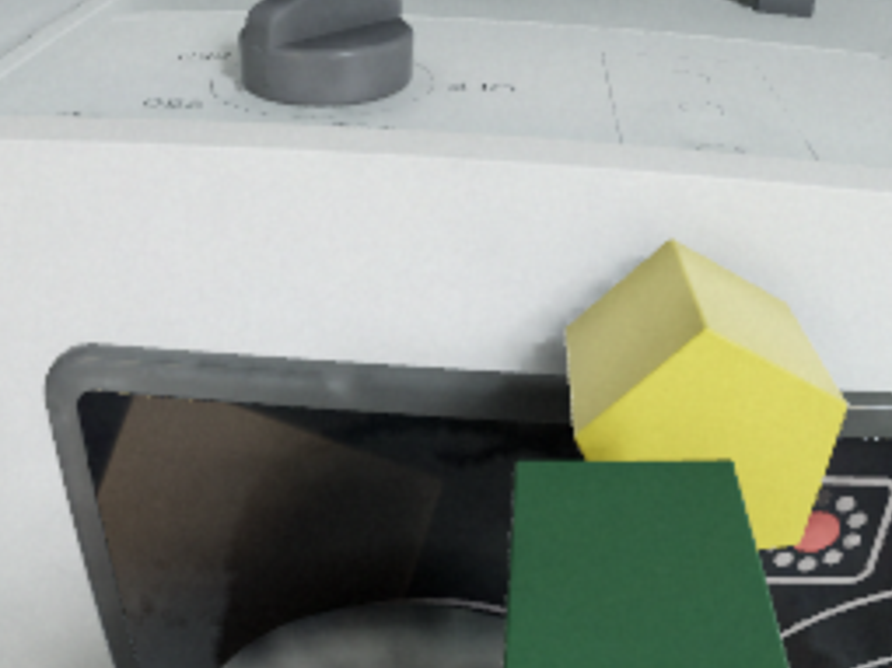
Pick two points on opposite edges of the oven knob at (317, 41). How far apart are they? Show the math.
Real size ~ 3.7 cm
Opposite edges: (237, 41), (411, 41)
Size in the image = 411 - 237 = 174 px
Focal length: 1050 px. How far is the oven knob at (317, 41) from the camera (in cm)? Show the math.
Distance from the camera = focal length * real size / size in the image = 1050 * 3.7 / 174 = 22.3 cm
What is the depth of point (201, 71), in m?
0.232
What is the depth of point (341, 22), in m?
0.219
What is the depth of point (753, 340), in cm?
14.8
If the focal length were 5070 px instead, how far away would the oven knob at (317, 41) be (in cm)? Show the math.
Distance from the camera = focal length * real size / size in the image = 5070 * 3.7 / 174 = 107.8 cm
